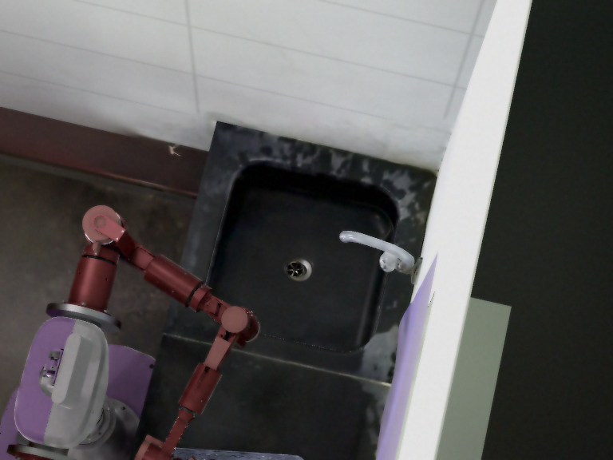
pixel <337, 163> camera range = 4.3 m
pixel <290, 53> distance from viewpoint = 3.7 m
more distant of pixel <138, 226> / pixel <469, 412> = pixel <138, 226>
